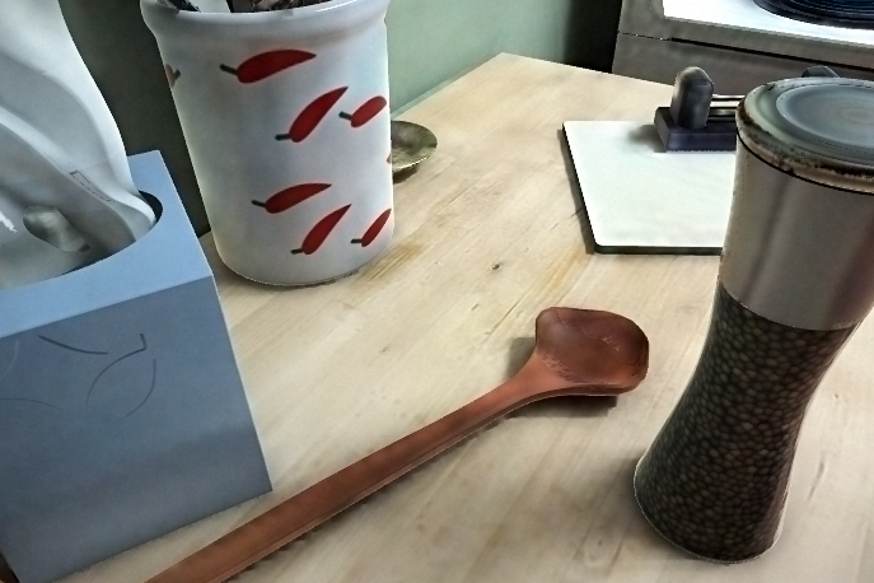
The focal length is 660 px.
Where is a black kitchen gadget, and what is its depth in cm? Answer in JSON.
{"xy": [705, 125], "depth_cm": 55.1}
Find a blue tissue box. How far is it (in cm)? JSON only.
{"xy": [51, 400], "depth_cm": 23.6}
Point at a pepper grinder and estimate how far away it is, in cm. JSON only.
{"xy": [725, 406], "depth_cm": 24.8}
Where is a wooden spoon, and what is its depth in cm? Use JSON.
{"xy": [562, 359], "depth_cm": 36.6}
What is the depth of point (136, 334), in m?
0.237
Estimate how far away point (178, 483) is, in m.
0.287
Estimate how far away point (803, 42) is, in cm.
77.7
